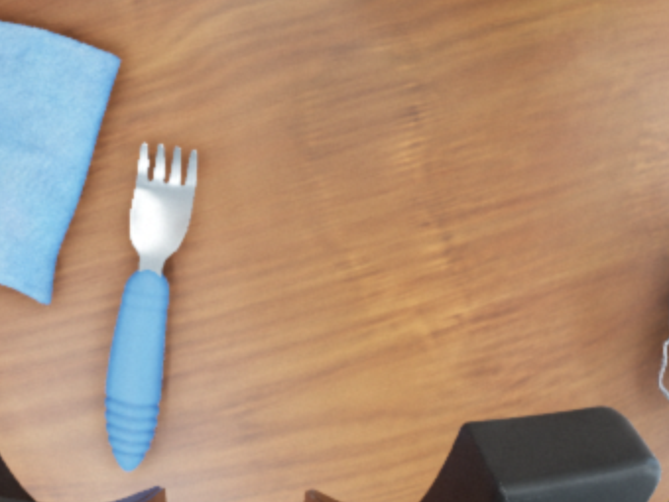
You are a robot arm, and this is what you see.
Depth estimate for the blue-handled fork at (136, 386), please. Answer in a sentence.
The blue-handled fork at (136, 386) sits 214 millimeters from the camera.
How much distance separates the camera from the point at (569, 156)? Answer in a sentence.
Relative to the camera, the point at (569, 156) sits at a depth of 248 millimeters.
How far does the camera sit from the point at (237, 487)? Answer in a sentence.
The z-distance from the camera to the point at (237, 487) is 237 millimeters.
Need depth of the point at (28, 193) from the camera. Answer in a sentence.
The point at (28, 193) appears at a camera distance of 209 millimeters.
